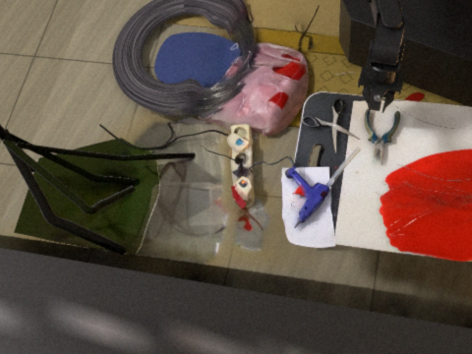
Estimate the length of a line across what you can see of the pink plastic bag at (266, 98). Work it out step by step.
Physical size: about 21.6 cm
Edge pixels: (239, 77), (292, 119)
Apparent size = sqrt((292 - 239)^2 + (119 - 77)^2) = 68 px
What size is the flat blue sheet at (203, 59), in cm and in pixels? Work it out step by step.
Physical size: about 25.3 cm
Edge pixels: (157, 54), (233, 63)
Apparent size = sqrt((233 - 157)^2 + (63 - 54)^2) = 77 px
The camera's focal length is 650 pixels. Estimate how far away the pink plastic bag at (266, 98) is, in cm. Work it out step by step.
Distance from the camera = focal length * physical size / apparent size = 650 * 21.6 / 68 = 206.5 cm
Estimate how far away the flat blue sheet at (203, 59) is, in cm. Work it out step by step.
Distance from the camera = focal length * physical size / apparent size = 650 * 25.3 / 77 = 213.6 cm
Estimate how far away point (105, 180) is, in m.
1.88
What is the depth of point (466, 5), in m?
1.82
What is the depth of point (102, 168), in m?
1.98
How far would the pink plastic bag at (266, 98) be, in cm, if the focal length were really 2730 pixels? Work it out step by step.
Distance from the camera = focal length * physical size / apparent size = 2730 * 21.6 / 68 = 867.2 cm
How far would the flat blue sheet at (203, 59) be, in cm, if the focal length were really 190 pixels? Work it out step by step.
Distance from the camera = focal length * physical size / apparent size = 190 * 25.3 / 77 = 62.4 cm
